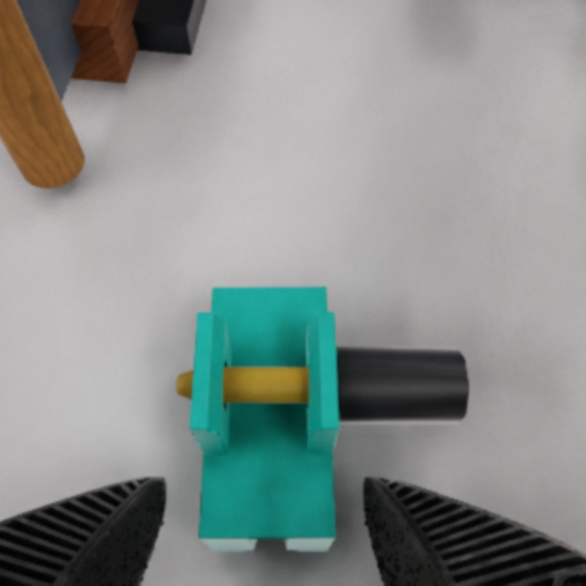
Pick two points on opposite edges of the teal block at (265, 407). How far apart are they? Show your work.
Actual span ≈ 6.2 cm
Edges: (265, 286), (265, 538)
Apparent span = 538 - 286 = 252 px
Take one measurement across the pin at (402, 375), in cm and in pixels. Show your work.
Actual span ≈ 1.7 cm
Edges: (402, 347), (402, 424)
Apparent span = 424 - 347 = 77 px
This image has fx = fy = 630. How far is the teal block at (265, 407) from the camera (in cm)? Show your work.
Depth = focal length · actual span / apparent span = 630 · 6.2 / 252 = 15.5 cm
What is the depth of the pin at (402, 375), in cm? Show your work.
Depth = focal length · actual span / apparent span = 630 · 1.7 / 77 = 13.9 cm
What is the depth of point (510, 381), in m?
0.188
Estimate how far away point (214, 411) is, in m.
0.130
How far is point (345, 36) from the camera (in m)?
0.254
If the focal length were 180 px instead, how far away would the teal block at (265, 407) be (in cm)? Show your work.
Depth = focal length · actual span / apparent span = 180 · 6.2 / 252 = 4.4 cm
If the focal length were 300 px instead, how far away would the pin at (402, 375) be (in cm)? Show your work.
Depth = focal length · actual span / apparent span = 300 · 1.7 / 77 = 6.6 cm
